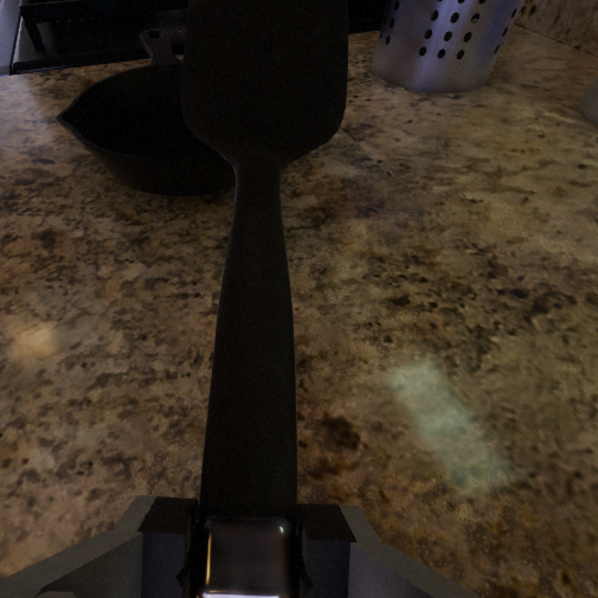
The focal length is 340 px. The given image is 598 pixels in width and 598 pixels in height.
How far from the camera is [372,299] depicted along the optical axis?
0.186 meters

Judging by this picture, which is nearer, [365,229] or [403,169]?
[365,229]

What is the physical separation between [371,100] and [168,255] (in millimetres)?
263

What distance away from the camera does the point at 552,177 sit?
0.284 meters

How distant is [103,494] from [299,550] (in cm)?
8.1

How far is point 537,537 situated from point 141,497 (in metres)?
0.134

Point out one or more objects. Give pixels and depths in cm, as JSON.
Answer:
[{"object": "black spatula", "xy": [269, 65], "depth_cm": 20.1}, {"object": "silver utensil holder", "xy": [432, 62], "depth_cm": 35.5}]

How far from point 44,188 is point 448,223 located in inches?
10.71

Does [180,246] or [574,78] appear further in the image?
[574,78]

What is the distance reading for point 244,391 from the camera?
86 mm

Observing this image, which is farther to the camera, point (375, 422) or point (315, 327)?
point (315, 327)

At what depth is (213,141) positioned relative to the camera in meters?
0.165

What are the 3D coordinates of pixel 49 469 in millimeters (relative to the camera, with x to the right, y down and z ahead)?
(-96, 66, 108)

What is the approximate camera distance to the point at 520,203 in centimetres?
25.8

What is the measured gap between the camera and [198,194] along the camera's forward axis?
22.8cm

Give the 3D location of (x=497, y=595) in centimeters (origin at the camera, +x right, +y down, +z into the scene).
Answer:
(6.3, 9.5, 10.6)

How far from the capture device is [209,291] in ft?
0.581

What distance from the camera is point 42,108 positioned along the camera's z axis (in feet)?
0.987
